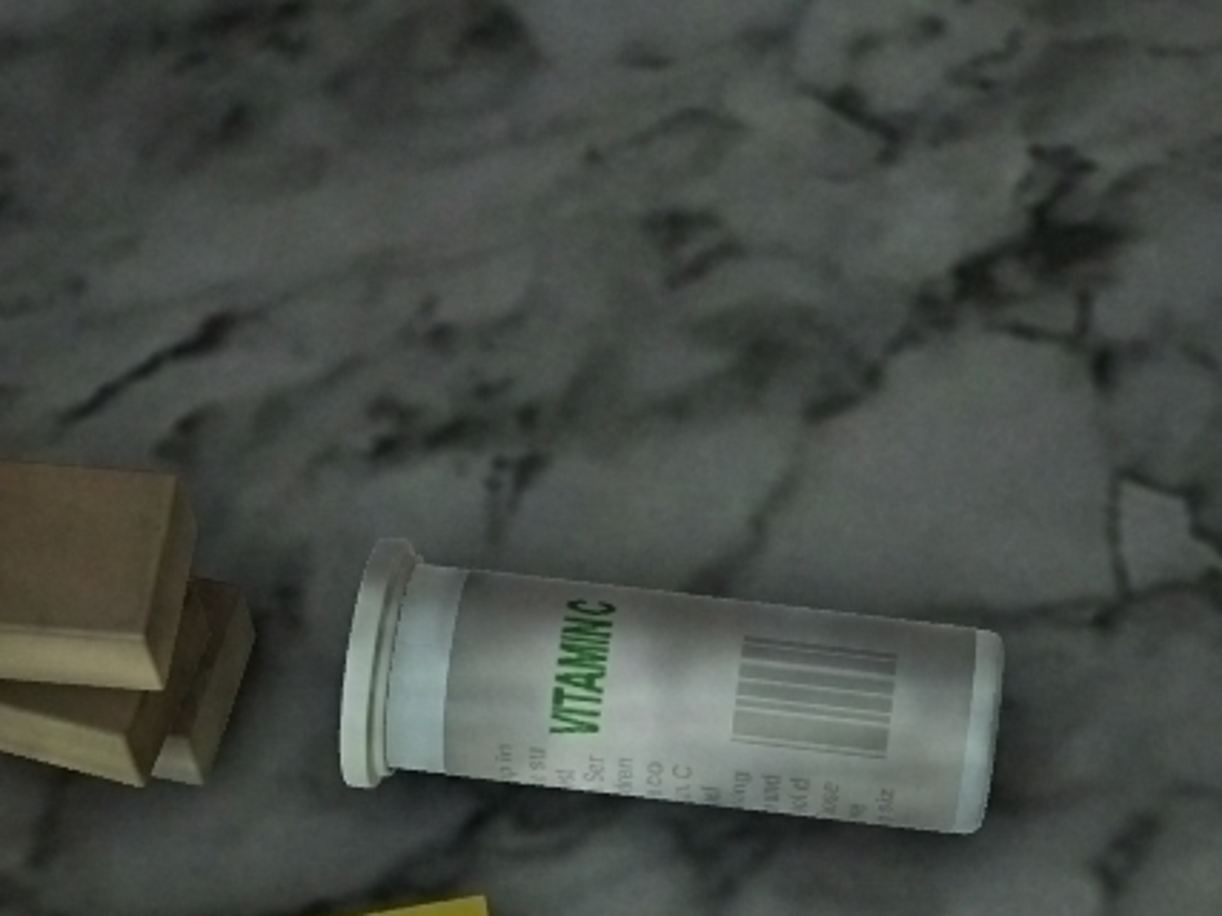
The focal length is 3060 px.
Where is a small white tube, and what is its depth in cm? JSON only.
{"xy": [805, 731], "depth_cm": 40.5}
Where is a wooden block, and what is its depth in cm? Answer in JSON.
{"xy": [233, 625], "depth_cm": 42.4}
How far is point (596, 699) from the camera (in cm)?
40.4
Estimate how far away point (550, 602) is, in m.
0.41
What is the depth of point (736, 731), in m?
0.41
